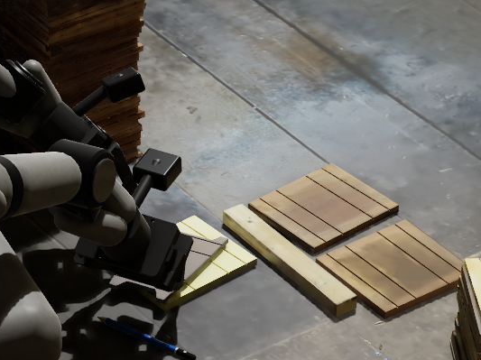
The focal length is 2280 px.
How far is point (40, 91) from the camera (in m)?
2.51
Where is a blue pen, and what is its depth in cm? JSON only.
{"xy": [177, 352], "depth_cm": 248.5}
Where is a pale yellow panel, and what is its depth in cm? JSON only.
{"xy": [229, 264], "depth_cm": 261.5}
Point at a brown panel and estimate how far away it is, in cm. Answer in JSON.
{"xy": [317, 203], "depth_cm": 272.4}
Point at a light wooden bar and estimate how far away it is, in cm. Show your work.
Pixel: (238, 223)
Edges: (280, 270), (298, 249)
Size in pixels = sqrt((298 - 280)^2 + (270 - 249)^2) = 28 px
Real size: about 3.3 cm
Depth = focal length * real size / size in pixels = 2280 * 3.3 / 28 = 268.7 cm
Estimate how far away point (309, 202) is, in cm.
272.5
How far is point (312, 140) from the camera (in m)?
2.86
